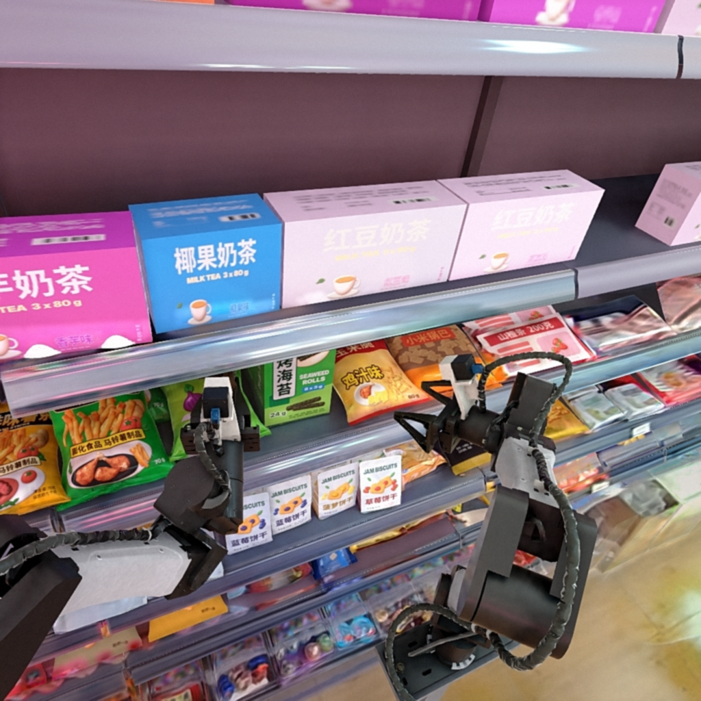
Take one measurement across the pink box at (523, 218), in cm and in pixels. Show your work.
Physical size ≈ 16.2 cm
Endpoints: (519, 173), (529, 266)
Apparent size = √((529 − 519)² + (266 − 173)²) = 94 px
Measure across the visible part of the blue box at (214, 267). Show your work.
Physical size ≈ 16.3 cm
Endpoints: (201, 198), (225, 320)
Apparent size = √((225 − 201)² + (320 − 198)²) = 124 px
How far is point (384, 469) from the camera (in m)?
1.149
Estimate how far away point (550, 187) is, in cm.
85.6
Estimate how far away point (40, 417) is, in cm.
81.7
